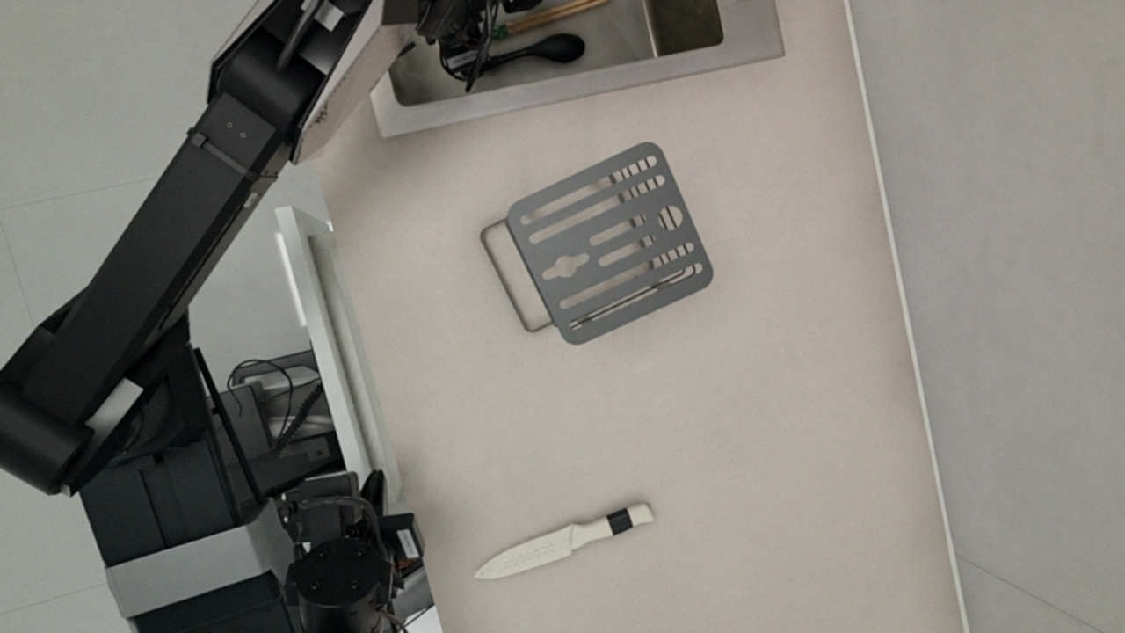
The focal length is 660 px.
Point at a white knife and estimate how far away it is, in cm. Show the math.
Pixel: (506, 563)
Edge pixels: (474, 577), (649, 508)
Apparent span = sqrt((649 - 474)^2 + (577 - 508)^2) = 188 px
True span ≈ 19.9 cm
Depth = focal length * true span / apparent span = 660 * 19.9 / 188 = 69.9 cm
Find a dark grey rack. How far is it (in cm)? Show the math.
Pixel: (577, 243)
Edge pixels: (564, 179), (631, 322)
Apparent span = sqrt((631 - 564)^2 + (322 - 179)^2) = 158 px
True span ≈ 11.7 cm
Depth = focal length * true span / apparent span = 660 * 11.7 / 158 = 48.9 cm
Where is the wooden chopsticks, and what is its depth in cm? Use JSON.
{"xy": [526, 20], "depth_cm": 85.3}
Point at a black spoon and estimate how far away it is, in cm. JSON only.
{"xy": [574, 46], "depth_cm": 85.5}
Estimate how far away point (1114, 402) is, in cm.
54.9
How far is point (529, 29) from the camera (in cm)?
86.2
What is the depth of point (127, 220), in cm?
134.5
